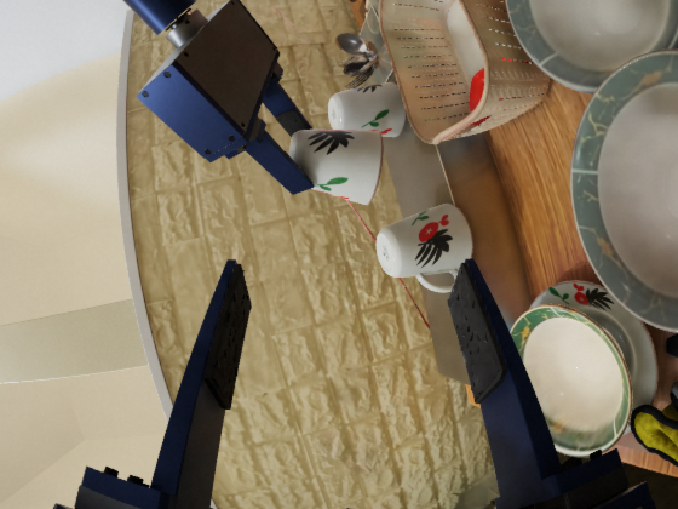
**Tell me whether the beige plastic basket at (473, 41) is left or right of the end effector.
A) right
B) left**
A) right

**Could you say whether the spot at (421, 115) or the rooster mug at (362, 152) is closer to the end effector tips?
A) the rooster mug at (362, 152)
B) the spot at (421, 115)**
A) the rooster mug at (362, 152)

**Is the pointing axis of your fingers within 30 millimetres of the spot at (378, 141)?
A) No
B) Yes**
A) No

**Would the gripper still be short of the beige plastic basket at (473, 41) after advancing 190 millimetres in the direction it points?
A) Yes
B) No**
A) Yes

